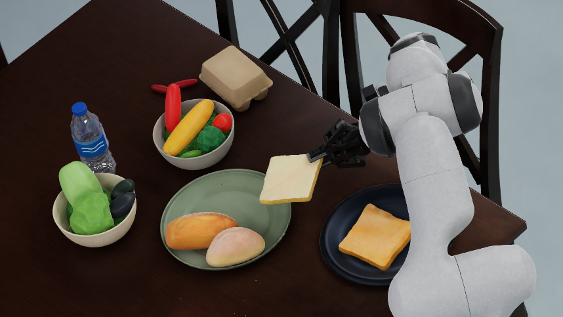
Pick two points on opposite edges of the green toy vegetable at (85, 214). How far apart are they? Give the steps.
Actual span ≈ 8.4 cm
Edge pixels: (69, 219), (109, 209)
Span in pixels = √((109 - 69)² + (219 - 209)²) = 41 px
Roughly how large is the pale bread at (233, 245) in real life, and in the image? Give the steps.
Actual span ≈ 11.2 cm
Edge pixels: (207, 251), (263, 239)
Span in pixels = √((263 - 207)² + (251 - 239)²) = 57 px
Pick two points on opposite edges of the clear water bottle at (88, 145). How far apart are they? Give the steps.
Actual span ≈ 6.5 cm
Edge pixels: (77, 150), (107, 139)
Span in pixels = √((107 - 77)² + (150 - 139)²) = 32 px
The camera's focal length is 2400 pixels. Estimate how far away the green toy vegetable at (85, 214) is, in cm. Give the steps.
Depth = focal length · actual span / span in pixels = 2400 · 8.4 / 41 = 491.7 cm
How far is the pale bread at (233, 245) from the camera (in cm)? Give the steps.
Depth = focal length · actual span / span in pixels = 2400 · 11.2 / 57 = 471.6 cm
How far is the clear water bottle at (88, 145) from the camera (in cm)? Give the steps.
Depth = focal length · actual span / span in pixels = 2400 · 6.5 / 32 = 487.5 cm
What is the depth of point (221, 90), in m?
4.938
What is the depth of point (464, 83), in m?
4.160
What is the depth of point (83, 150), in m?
4.806
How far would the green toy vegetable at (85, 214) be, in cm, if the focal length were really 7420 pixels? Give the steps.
Depth = focal length · actual span / span in pixels = 7420 · 8.4 / 41 = 1520.2 cm
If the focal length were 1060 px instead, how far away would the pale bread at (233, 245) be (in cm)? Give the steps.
Depth = focal length · actual span / span in pixels = 1060 · 11.2 / 57 = 208.3 cm
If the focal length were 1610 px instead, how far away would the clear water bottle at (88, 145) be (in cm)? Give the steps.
Depth = focal length · actual span / span in pixels = 1610 · 6.5 / 32 = 327.0 cm
